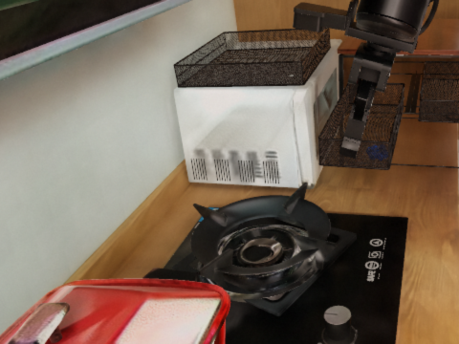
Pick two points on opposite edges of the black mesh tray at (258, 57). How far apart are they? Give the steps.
Real size ≈ 31.2 cm
Edges: (180, 59), (324, 56)
Apparent size = √((324 - 180)² + (59 - 56)²) = 144 px
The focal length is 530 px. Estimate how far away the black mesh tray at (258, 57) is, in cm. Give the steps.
Distance from the camera = focal length · real size / apparent size = 530 · 31.2 / 144 = 114.8 cm
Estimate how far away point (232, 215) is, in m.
0.983
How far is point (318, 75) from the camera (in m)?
1.113
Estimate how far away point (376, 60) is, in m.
0.735
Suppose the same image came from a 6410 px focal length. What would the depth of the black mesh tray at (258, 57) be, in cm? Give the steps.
Distance from the camera = focal length · real size / apparent size = 6410 · 31.2 / 144 = 1388.8 cm
